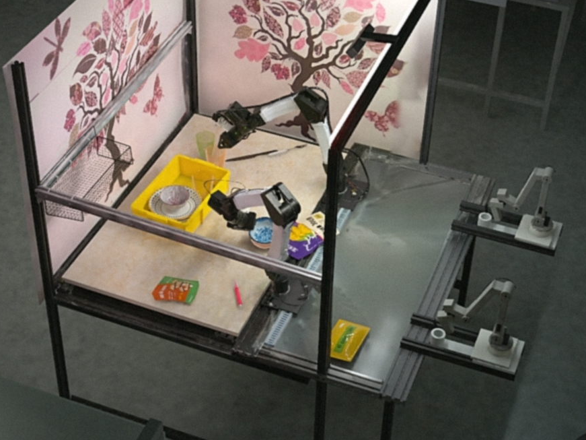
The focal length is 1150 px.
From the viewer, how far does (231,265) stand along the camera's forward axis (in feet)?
13.863

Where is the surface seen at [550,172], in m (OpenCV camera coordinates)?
(0.923, -0.172, 4.137)

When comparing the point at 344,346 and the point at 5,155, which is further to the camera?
the point at 5,155

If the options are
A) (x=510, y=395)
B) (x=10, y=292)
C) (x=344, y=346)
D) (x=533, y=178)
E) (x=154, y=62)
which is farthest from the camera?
(x=10, y=292)

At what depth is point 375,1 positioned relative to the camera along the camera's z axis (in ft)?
14.254

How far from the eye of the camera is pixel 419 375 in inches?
190.80

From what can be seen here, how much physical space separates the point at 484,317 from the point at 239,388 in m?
1.155

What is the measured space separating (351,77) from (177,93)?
787mm

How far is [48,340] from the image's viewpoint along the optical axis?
495.2 centimetres

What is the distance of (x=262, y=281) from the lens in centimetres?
416.5

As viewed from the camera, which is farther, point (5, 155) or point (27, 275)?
point (5, 155)

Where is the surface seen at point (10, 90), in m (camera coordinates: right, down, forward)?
(-0.875, -0.400, 3.553)

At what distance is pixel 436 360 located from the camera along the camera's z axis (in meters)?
4.911

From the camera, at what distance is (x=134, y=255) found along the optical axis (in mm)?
4255

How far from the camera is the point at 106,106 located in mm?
4266

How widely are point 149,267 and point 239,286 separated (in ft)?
1.136

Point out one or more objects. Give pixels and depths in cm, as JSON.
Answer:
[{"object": "yellow food packet", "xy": [350, 337], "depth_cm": 392.0}]

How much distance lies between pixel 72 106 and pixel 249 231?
777 mm
